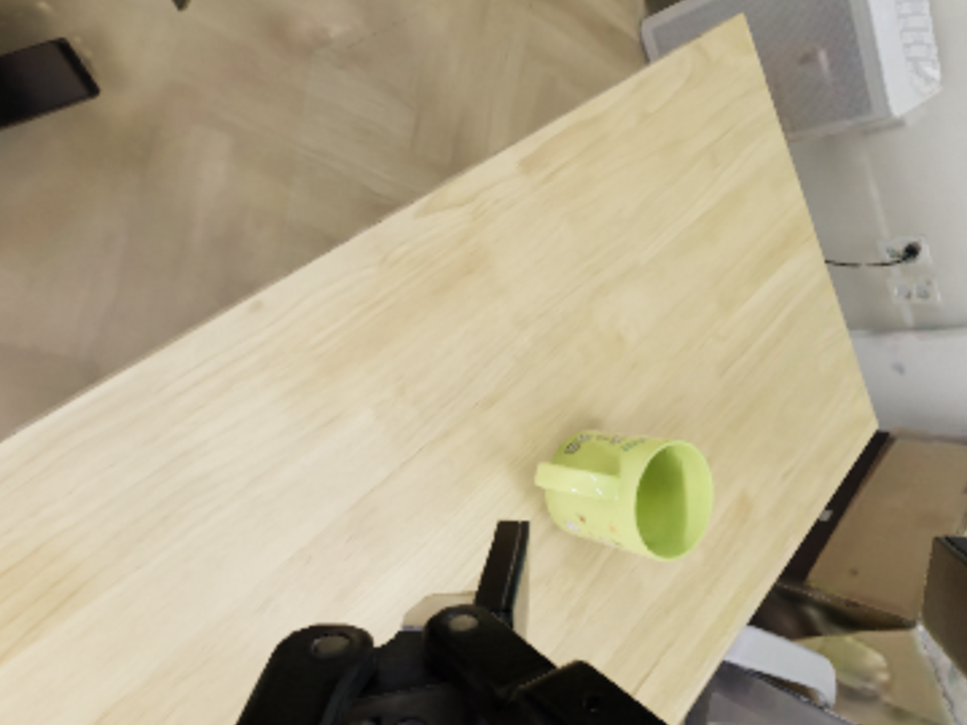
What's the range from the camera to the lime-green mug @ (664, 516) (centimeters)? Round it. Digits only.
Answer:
54
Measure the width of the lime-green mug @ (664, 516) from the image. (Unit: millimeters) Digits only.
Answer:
79
